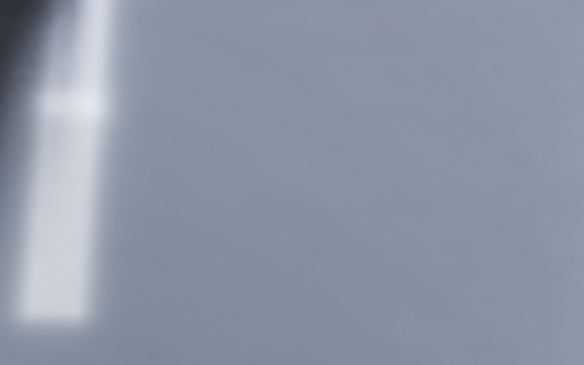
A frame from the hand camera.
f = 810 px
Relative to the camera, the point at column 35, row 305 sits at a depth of 78 mm.
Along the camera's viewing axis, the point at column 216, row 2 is 82 mm out.
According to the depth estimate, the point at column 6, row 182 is 80 mm from the camera.
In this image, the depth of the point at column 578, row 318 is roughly 75 mm.
